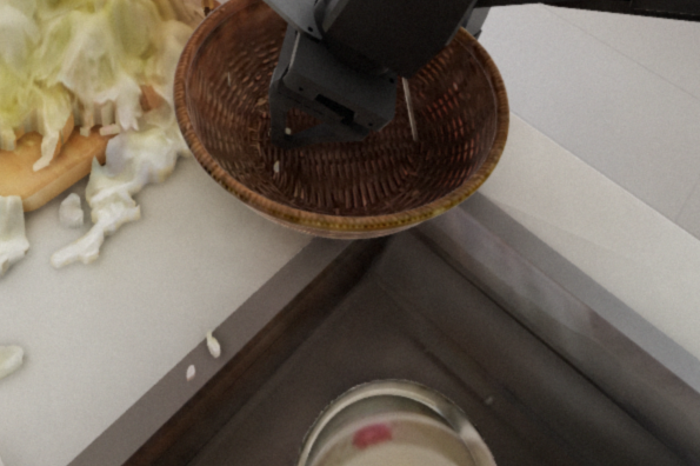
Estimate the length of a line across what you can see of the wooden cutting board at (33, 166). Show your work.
Actual size: about 5.8 cm
Opposite edges: (31, 131), (36, 209)
Size in pixels = sqrt((36 - 31)^2 + (209 - 131)^2) = 78 px
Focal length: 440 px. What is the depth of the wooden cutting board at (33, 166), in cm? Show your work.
Depth = focal length * actual size / size in pixels = 440 * 5.8 / 78 = 32.7 cm
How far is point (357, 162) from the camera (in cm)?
34.7
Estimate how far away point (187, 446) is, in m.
0.355
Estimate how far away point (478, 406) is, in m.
0.462
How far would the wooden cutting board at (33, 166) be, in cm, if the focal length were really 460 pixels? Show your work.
Depth = focal length * actual size / size in pixels = 460 * 5.8 / 78 = 34.2 cm
